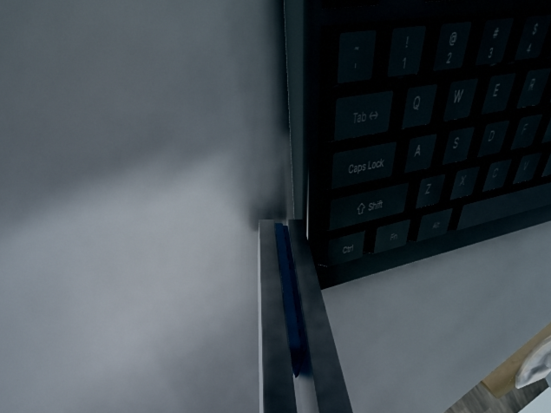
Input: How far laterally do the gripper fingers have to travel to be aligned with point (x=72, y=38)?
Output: Measured sideways from the fingers, the position of point (x=72, y=38) is 67 millimetres left.
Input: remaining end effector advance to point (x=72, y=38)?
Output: Ignoring sideways offset, point (x=72, y=38) is ahead of the fingertips along the approach axis by 20 millimetres.
